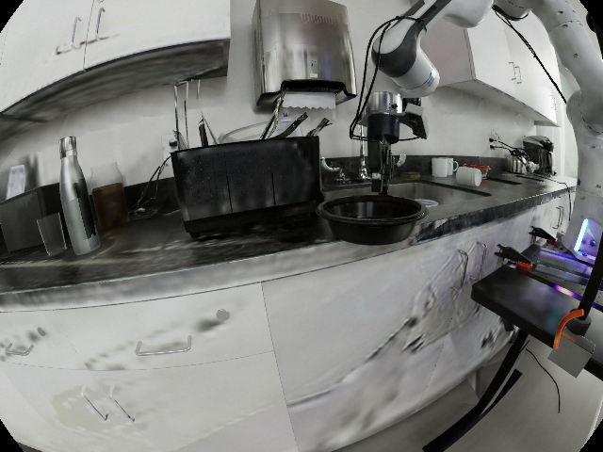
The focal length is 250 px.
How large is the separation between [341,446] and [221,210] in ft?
3.002

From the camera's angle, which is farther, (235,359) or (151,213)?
(151,213)

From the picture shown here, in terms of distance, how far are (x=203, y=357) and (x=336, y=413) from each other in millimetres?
432

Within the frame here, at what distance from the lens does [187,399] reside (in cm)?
38.6

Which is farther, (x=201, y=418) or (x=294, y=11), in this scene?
(x=294, y=11)

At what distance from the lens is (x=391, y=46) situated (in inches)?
13.48

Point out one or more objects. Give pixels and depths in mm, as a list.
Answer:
- round black container (391, 227): 320 mm
- black rectangular container (234, 173): 376 mm
- paper towel (322, 97): 765 mm
- drinking glass (46, 230): 363 mm
- steel bottle (69, 189): 343 mm

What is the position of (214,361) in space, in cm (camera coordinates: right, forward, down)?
(-15.7, 37.9, 24.3)

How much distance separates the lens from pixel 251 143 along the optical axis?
37.0cm

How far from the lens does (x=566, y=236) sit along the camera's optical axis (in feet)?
1.111

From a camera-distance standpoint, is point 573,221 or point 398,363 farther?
point 398,363

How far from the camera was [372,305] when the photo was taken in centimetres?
45.1

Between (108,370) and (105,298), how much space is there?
0.638ft

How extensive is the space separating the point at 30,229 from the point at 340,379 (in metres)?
0.977

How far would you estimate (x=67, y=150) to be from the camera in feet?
1.086

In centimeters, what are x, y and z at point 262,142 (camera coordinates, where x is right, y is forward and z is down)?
(-6.2, 37.6, -13.3)

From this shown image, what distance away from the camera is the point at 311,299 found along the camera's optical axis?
402 millimetres

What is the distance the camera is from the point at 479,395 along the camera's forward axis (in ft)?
2.338
